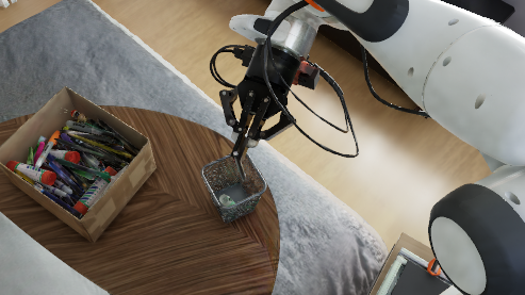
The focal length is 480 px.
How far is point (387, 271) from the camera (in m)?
1.100
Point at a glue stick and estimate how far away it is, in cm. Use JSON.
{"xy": [29, 170], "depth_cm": 92.2}
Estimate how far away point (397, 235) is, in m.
1.905
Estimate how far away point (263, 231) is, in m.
0.934
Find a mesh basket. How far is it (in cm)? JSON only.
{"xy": [239, 189], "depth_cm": 98.3}
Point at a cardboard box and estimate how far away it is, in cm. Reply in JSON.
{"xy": [113, 198], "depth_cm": 89.5}
